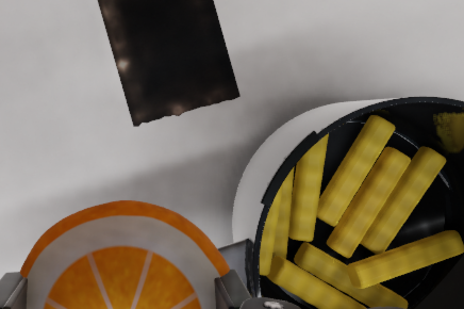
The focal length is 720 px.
Image vertical correction to aim the jaws at the yellow fry at (391, 169) = up
the yellow fry at (391, 169) side-to-side offset relative to the gripper = right by 113 millimeters
the yellow fry at (391, 169) ahead of fingertips along the approach axis = 123 millimeters
